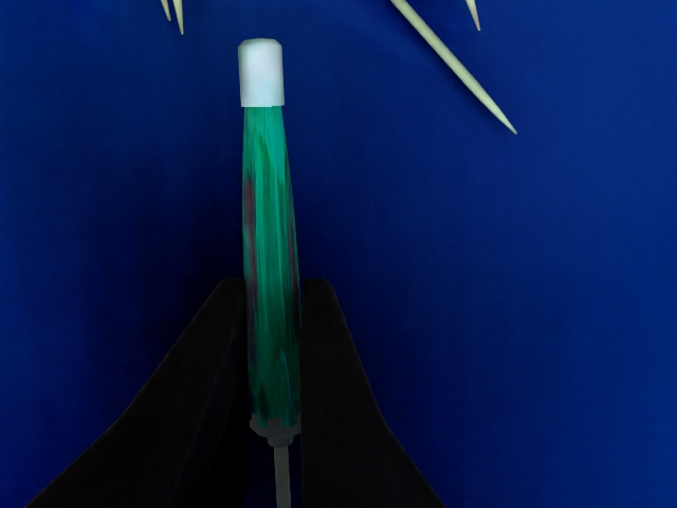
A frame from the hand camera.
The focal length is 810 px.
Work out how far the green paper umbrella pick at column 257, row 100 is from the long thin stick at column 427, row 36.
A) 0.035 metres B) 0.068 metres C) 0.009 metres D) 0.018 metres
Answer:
B) 0.068 metres
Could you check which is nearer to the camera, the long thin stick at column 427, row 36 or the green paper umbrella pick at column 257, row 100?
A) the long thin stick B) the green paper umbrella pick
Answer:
B) the green paper umbrella pick
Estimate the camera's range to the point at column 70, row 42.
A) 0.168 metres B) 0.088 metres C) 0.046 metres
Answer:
A) 0.168 metres
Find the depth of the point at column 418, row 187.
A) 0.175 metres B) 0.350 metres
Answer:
A) 0.175 metres
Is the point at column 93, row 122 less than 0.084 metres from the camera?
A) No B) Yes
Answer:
A) No
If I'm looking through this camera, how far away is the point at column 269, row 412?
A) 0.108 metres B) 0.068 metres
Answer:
A) 0.108 metres
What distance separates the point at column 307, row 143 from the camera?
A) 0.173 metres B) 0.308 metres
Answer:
A) 0.173 metres
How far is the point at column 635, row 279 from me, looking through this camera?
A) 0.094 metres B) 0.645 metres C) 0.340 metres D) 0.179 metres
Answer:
D) 0.179 metres
